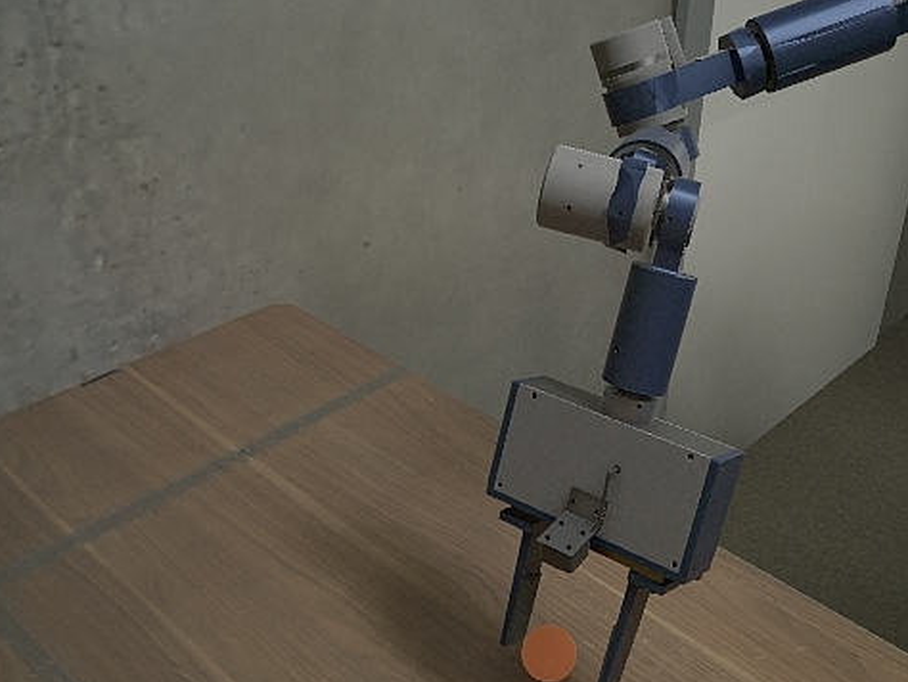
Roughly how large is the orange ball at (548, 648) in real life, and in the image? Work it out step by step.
Physical span ≈ 4.1 cm
Edge pixels: (548, 624), (548, 681)
Apparent span = 681 − 624 = 57 px
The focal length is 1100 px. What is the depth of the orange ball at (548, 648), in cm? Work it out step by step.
Distance from the camera = focal length × physical span / apparent span = 1100 × 4.1 / 57 = 79.1 cm
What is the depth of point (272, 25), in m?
1.195
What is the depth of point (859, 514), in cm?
236.8
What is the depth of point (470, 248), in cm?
158.1
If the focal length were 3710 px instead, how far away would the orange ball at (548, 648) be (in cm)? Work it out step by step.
Distance from the camera = focal length × physical span / apparent span = 3710 × 4.1 / 57 = 266.9 cm
